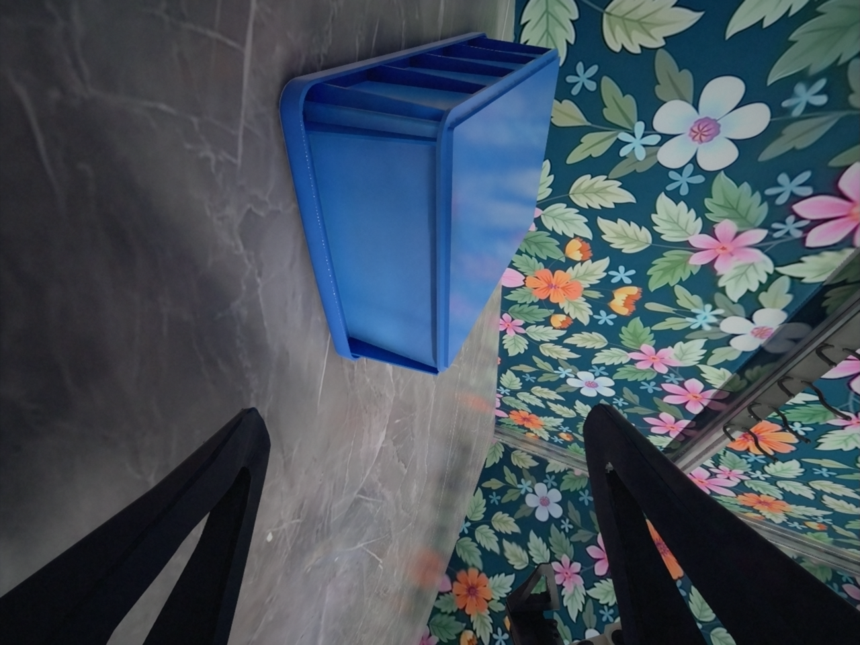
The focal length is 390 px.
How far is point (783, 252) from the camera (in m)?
0.429
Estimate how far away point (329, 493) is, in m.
0.249
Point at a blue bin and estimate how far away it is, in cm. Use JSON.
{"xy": [429, 132], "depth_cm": 12.7}
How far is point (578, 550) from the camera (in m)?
0.922
